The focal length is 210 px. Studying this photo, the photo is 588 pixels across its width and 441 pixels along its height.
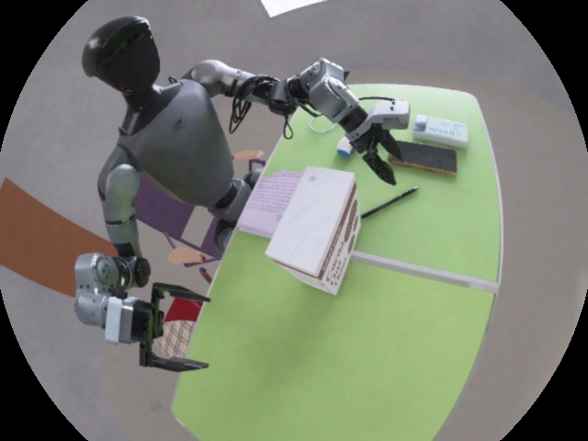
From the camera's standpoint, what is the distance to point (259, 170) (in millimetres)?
676

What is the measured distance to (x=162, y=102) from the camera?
0.276 metres

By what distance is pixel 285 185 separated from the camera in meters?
0.521

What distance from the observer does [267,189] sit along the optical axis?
53.8 cm

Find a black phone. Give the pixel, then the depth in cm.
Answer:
[418, 154], 40.0 cm

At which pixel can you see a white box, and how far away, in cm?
[307, 238], 24.1 cm

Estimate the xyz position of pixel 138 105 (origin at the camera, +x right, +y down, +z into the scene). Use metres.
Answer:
(-0.271, -0.201, 0.250)

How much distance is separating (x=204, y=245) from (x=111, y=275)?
0.819m

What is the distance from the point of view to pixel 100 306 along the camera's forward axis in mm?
164

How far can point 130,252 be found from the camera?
31.3 centimetres

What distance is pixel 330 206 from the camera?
0.248m

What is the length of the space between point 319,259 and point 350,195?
0.320 ft

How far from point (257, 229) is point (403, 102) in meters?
0.404

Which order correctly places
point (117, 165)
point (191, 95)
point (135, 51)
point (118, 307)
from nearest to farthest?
1. point (118, 307)
2. point (135, 51)
3. point (117, 165)
4. point (191, 95)

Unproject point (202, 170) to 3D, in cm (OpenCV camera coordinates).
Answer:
(-19.4, -10.6, 40.4)

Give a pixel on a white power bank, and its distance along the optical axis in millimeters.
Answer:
[433,128], 393 millimeters

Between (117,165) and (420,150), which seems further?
(420,150)

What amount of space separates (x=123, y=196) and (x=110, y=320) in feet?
0.741

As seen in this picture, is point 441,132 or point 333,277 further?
point 441,132

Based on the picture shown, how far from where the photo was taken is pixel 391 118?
9.78 inches
